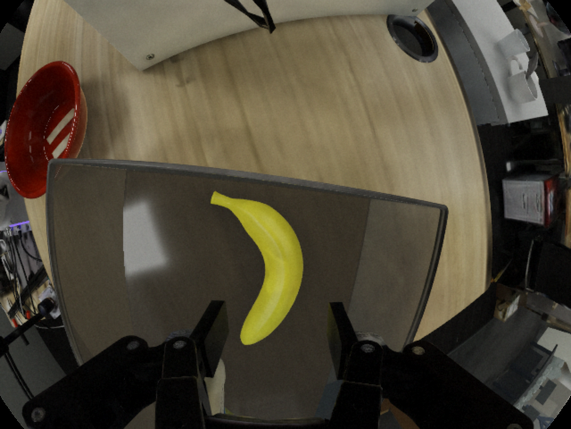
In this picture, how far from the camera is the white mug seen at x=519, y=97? 11.0 inches.
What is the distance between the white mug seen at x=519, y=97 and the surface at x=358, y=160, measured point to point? 19.2 inches.
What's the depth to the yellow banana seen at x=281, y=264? 8.1 inches.
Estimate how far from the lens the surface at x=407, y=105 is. 9.5 inches.
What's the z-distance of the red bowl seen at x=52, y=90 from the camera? 6.3 inches.
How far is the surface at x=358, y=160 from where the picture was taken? 9.6 inches.
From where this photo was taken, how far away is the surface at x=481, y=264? 11.8 inches.
